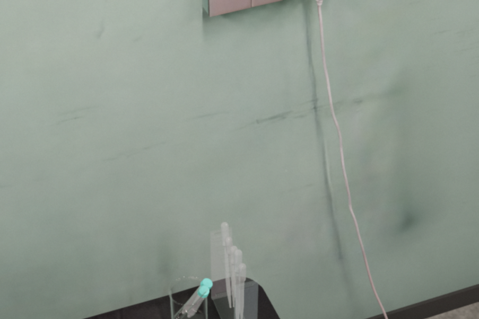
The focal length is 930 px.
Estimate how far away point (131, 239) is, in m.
2.150
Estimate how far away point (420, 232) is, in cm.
253.2
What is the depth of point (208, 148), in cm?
205.1
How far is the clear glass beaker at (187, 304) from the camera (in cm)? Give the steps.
Actual span ≈ 7.1 cm
Edges: (170, 307), (207, 302)
Apparent span = √((207 - 170)² + (307 - 302)²) = 37 px
Depth = focal length · actual span / apparent span = 930 · 7.1 / 37 = 178.5 cm
